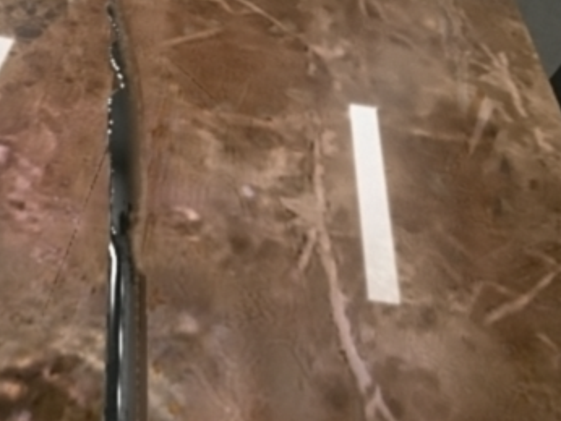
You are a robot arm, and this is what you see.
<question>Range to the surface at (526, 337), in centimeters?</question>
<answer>26.1 cm</answer>
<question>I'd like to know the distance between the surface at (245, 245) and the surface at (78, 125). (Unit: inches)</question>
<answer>3.5 in</answer>
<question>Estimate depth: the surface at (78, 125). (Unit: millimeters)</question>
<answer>265 mm</answer>
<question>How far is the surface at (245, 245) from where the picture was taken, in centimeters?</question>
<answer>25.1 cm</answer>
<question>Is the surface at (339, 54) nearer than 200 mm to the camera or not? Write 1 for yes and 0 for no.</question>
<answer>0</answer>
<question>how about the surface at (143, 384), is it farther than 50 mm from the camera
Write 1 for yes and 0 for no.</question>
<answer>1</answer>
